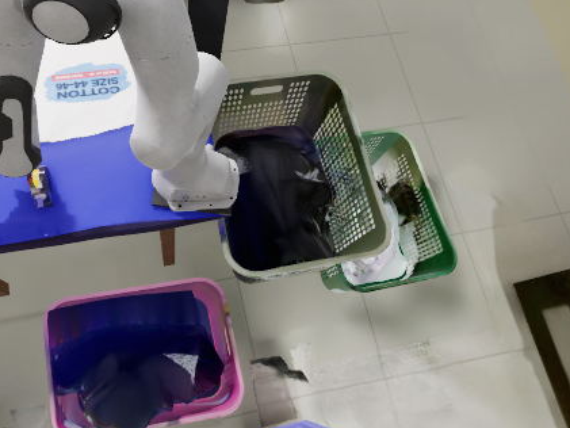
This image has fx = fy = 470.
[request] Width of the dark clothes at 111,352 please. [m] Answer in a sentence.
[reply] From the image, the width of the dark clothes at 111,352 is estimated at 0.51 metres.
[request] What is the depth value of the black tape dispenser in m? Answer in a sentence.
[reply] The estimated depth of the black tape dispenser from the camera is 1.15 metres.
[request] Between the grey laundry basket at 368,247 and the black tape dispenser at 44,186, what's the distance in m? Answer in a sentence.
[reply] The vector from the grey laundry basket at 368,247 to the black tape dispenser at 44,186 has a length of 0.88 metres.
